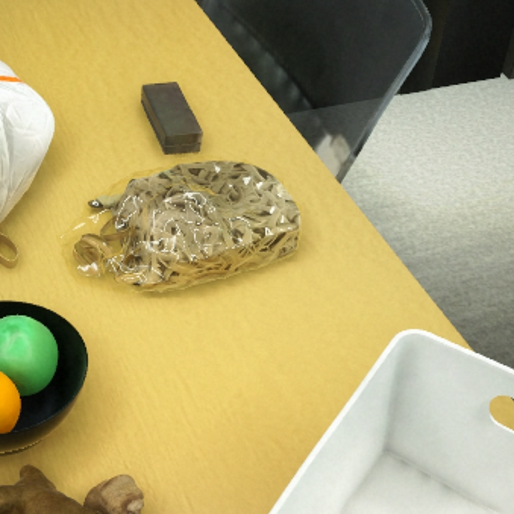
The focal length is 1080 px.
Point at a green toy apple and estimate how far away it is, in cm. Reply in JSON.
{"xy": [14, 346], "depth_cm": 102.8}
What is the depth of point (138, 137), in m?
1.42
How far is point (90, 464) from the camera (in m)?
1.03
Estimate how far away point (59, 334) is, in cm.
108.6
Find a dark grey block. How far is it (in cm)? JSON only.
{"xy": [164, 119], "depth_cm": 140.3}
